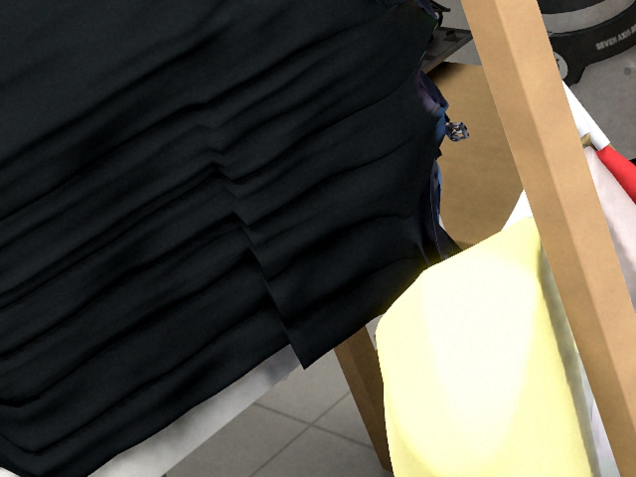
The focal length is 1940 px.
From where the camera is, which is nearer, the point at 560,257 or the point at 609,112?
the point at 560,257

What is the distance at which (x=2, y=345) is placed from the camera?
1267 mm

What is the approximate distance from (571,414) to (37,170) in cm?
40.1

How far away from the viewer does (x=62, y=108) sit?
1242 mm

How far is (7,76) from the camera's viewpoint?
4.063 ft

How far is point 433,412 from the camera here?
0.990 metres

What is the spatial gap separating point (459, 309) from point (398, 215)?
40.1 cm

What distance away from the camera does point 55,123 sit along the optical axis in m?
1.238

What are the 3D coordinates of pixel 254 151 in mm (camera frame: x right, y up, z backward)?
(-43, 59, -1315)

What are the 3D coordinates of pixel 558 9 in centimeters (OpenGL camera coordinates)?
(22.5, 21.4, -181.4)

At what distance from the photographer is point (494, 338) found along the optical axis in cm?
99.1

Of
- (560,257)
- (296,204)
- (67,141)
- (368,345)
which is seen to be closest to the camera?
(560,257)

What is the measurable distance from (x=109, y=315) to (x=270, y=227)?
128mm

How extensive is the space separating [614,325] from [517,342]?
53 millimetres

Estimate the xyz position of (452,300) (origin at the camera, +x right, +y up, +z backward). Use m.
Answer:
(0.070, -0.032, -1.003)

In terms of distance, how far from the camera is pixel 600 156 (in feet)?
3.501

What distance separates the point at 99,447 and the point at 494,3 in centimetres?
54.4

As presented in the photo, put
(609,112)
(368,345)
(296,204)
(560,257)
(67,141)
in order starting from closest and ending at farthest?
(560,257)
(67,141)
(296,204)
(609,112)
(368,345)

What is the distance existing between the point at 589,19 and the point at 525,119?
90.1 centimetres

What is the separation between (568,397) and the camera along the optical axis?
103.9 centimetres

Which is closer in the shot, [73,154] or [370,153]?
[73,154]

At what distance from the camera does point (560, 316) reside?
1038mm

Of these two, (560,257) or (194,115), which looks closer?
(560,257)
